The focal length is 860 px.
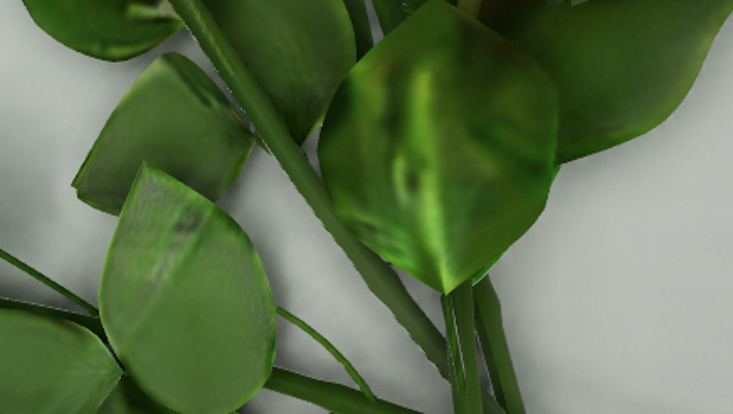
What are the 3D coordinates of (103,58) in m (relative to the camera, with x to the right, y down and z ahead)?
(-0.054, -0.031, 0.175)

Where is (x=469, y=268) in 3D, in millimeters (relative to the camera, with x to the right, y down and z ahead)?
(17, 11, 155)

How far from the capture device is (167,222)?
15.8 centimetres

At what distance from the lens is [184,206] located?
0.16 m

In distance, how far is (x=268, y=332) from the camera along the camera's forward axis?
6.53 inches

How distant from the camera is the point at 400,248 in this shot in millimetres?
150

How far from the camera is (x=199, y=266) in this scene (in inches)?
6.31

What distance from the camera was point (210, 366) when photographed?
167 mm

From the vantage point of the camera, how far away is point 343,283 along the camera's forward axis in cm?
18.8

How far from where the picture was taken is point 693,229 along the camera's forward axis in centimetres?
19.0

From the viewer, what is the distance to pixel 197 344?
0.546 feet
